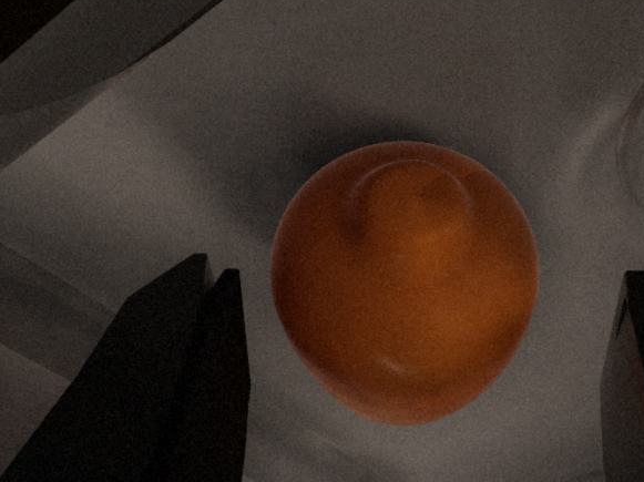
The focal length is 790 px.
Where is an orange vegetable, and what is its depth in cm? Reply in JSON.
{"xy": [379, 264], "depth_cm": 8.1}
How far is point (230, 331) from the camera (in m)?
0.092
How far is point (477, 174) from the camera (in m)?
0.091
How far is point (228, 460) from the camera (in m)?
0.091
